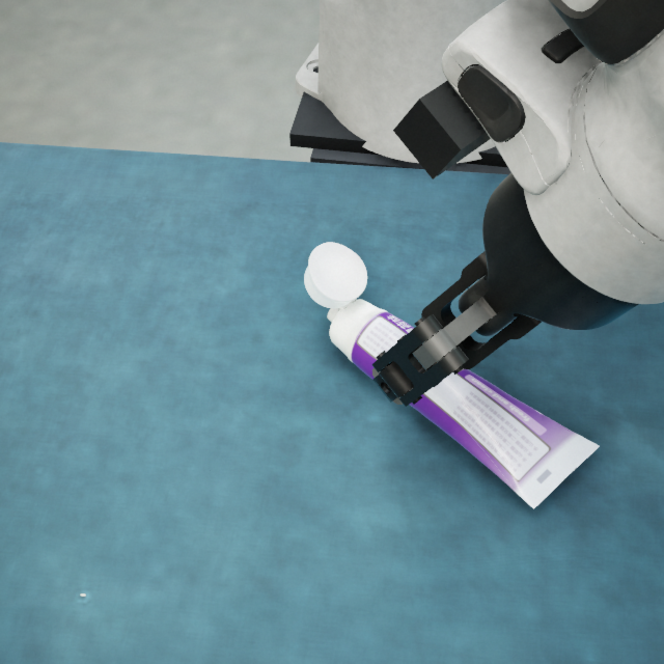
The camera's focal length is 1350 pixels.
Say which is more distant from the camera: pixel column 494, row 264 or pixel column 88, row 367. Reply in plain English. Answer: Pixel column 88, row 367, by depth.
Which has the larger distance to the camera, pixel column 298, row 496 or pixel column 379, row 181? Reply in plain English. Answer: Pixel column 379, row 181 is the more distant one.
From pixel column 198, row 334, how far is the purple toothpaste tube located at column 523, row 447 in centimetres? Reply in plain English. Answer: About 19.8 cm, straight-line.
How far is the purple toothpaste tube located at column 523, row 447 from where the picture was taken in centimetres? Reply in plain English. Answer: Depth: 66.3 cm.
